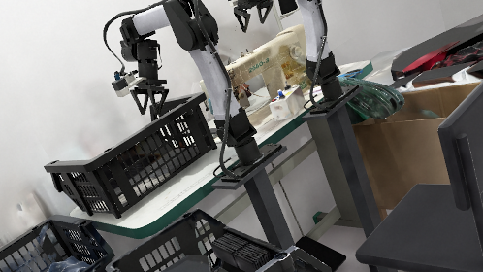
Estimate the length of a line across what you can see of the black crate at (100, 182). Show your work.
Physical size ≈ 50.5 cm
Edges: (69, 198), (206, 120)
Apparent size = sqrt((206 - 69)^2 + (198 - 120)^2) = 158 px
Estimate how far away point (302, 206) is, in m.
2.460
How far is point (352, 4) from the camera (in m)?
2.670
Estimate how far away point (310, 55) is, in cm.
151.4
